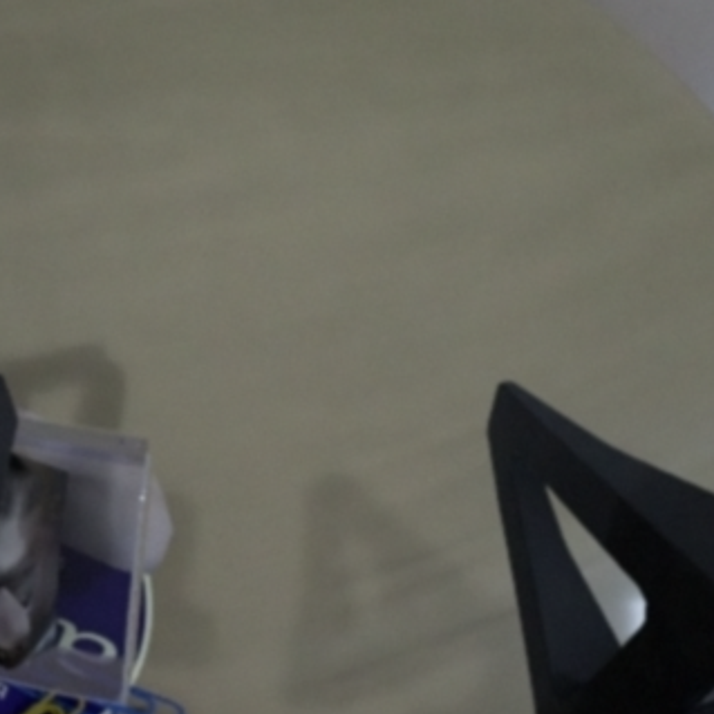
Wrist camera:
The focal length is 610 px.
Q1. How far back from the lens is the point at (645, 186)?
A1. 29.0 cm

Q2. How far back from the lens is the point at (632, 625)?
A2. 22.3 cm

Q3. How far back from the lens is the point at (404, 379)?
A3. 23.0 cm

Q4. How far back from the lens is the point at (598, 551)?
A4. 22.9 cm

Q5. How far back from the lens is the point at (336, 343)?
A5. 22.8 cm

